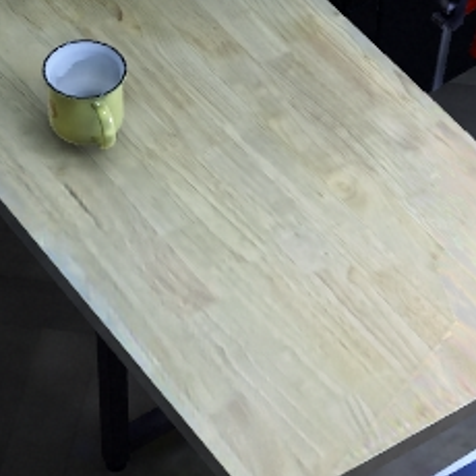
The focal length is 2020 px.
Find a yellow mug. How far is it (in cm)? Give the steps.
Position in the image: (92, 121)
Edge pixels: (80, 144), (85, 39)
Span in pixels = sqrt((85 - 80)**2 + (144 - 39)**2) = 105 px
Actual span ~ 12.2 cm
Depth = focal length * actual span / span in pixels = 2020 * 12.2 / 105 = 234.7 cm
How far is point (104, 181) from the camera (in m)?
2.30
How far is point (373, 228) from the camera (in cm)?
227.2
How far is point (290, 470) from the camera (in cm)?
205.6
